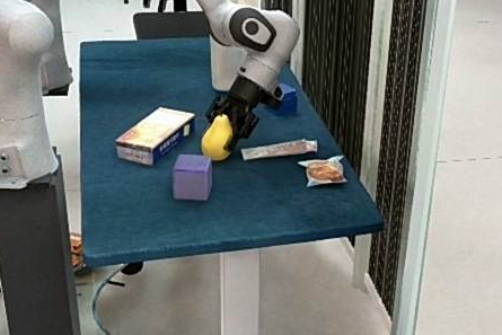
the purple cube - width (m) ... 0.08
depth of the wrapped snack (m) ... 1.76
